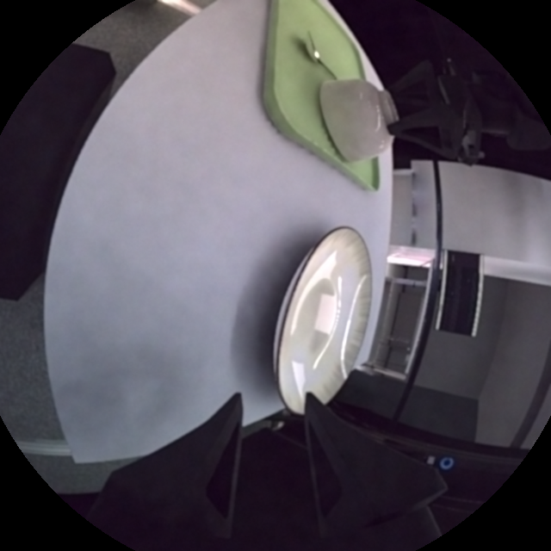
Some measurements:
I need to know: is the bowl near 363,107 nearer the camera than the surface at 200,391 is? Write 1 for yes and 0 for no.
0
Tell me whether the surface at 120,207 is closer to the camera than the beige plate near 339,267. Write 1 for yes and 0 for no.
1
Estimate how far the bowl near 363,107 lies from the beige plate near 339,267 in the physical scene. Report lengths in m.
0.173 m
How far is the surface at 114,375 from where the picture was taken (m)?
0.078 m
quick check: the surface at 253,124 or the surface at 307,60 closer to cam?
the surface at 253,124
